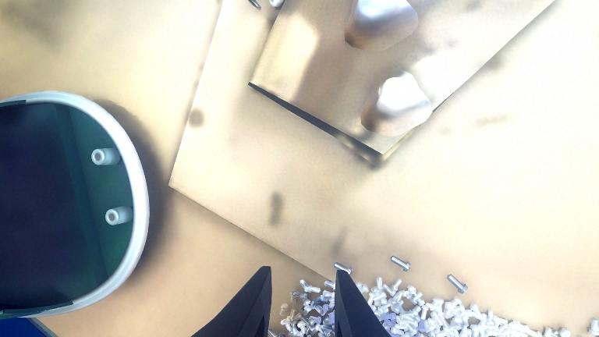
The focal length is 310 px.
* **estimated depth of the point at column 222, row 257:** 0.205 meters
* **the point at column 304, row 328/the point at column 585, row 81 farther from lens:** The point at column 304, row 328
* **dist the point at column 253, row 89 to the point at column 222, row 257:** 0.110 meters
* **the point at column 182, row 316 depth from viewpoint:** 0.216 meters
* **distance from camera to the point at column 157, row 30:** 0.207 meters
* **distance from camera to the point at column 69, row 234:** 0.194 meters
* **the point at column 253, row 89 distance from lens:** 0.189 meters
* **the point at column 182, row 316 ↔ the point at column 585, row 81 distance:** 0.268 meters
